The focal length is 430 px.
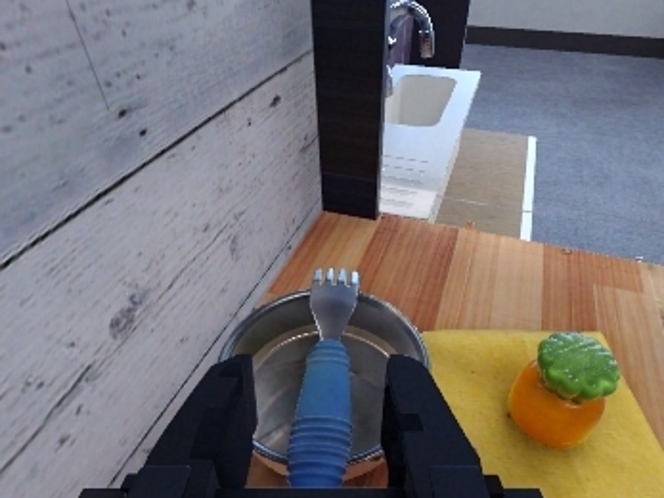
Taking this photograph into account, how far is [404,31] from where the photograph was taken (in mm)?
662

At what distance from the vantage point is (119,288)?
160 mm

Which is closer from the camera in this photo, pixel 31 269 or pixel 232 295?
pixel 31 269

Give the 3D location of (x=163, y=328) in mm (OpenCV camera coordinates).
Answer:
(-74, 36, 188)

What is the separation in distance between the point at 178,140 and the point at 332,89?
143 mm

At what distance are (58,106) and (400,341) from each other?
17.4 cm

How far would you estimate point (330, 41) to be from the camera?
274mm

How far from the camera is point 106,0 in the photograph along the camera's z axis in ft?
0.448

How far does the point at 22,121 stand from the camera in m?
0.118

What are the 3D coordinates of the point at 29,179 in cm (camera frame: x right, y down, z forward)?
(-8.4, -1.9, 12.2)

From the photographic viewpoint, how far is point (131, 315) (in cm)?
16.8

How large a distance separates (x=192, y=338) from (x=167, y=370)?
20 millimetres

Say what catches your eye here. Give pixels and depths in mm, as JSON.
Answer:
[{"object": "fork", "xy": [316, 443], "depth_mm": 153}]

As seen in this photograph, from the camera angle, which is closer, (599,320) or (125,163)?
(125,163)

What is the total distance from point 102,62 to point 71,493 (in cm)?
15.1

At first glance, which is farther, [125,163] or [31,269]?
[125,163]

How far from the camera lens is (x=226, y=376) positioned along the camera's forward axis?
0.113 m

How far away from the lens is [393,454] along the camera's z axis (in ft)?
0.296
